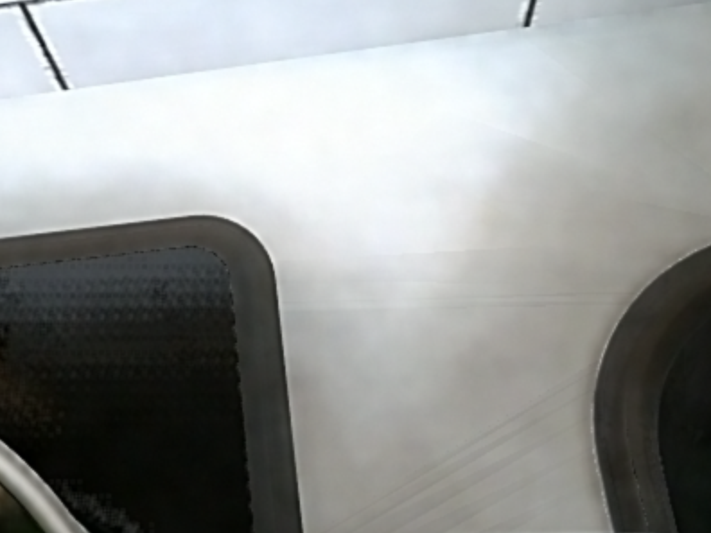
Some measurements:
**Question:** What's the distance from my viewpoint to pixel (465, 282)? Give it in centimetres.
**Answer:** 22.5 cm

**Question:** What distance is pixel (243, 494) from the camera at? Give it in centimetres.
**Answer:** 20.9 cm

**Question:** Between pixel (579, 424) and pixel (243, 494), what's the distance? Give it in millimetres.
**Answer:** 62 mm

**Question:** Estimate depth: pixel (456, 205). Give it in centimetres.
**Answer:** 23.0 cm

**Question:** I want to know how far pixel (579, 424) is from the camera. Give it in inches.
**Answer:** 8.5 in

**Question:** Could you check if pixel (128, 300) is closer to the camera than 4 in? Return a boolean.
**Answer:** false

